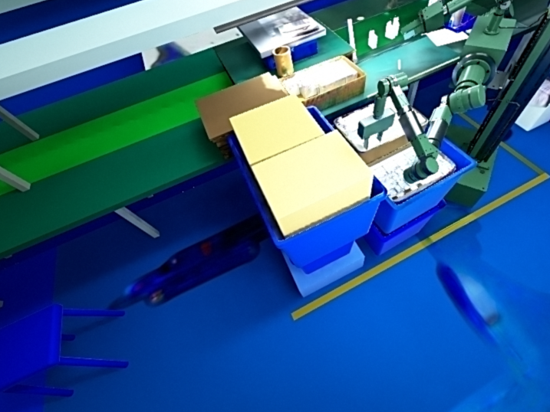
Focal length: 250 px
**Which of these two is further from the camera: the pale yellow box @ 265,132, the open brown box @ 329,99?**
The open brown box.

**Estimate the distance between the camera and the blue tote @ 392,216. Measure in m.**
1.06 metres.

**hey which is further back, the point at 404,24 or the point at 332,93**
The point at 404,24.

**what's the real distance the pale yellow box @ 265,132 to the open brown box @ 329,99
Measure in m.**
0.49 metres.

**The point at 215,150 — depth (m)?**
1.31 metres.

**Checking: how far is the point at 55,331 from my camera right now (m)?**
1.34 metres.

**please estimate depth for the point at 140,26
Measure in m.**
1.16 metres.

**Tell me how far into the scene the point at 241,99 sits, measured from the camera. Measure in m.**
1.25 metres.

